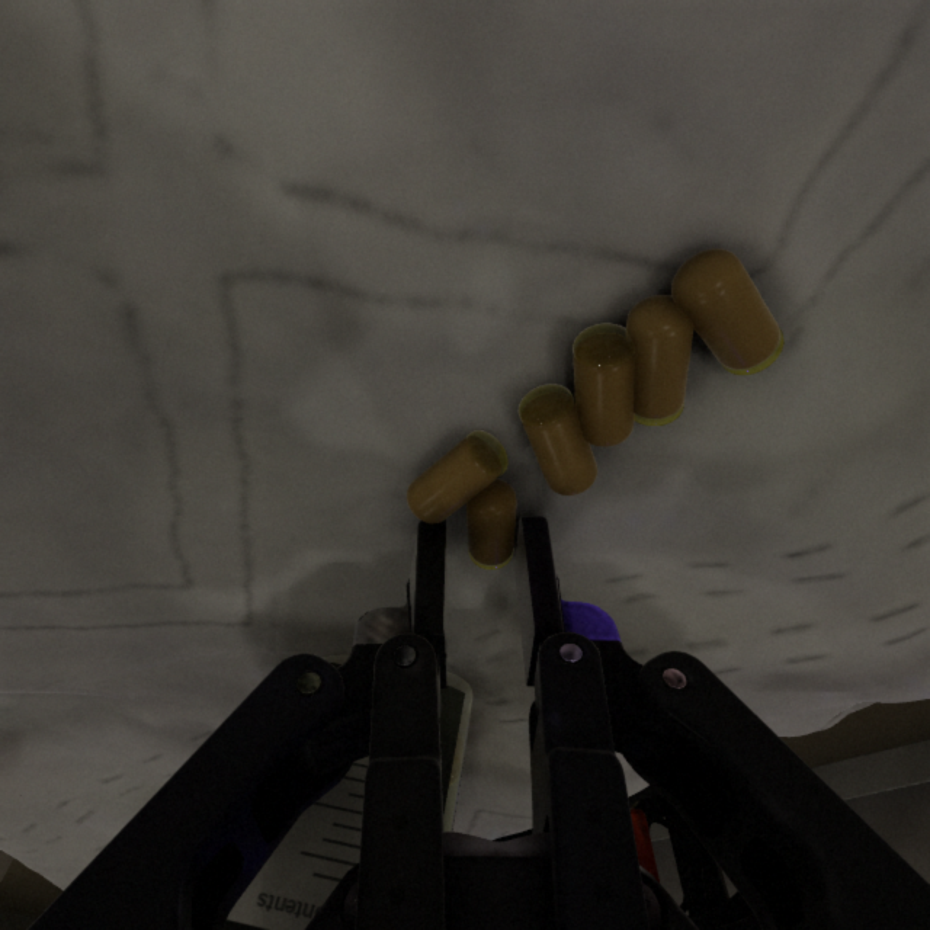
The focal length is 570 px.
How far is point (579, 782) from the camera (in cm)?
8.7
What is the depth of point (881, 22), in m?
0.08
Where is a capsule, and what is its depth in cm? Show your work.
Pixel: (486, 541)
Endpoints: (466, 523), (515, 523)
Size in pixels = 515 - 466 = 49 px
Real size ≈ 1.2 cm
Distance from the camera = focal length × real size / size in pixels = 570 × 1.2 / 49 = 14.0 cm
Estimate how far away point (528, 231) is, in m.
0.10
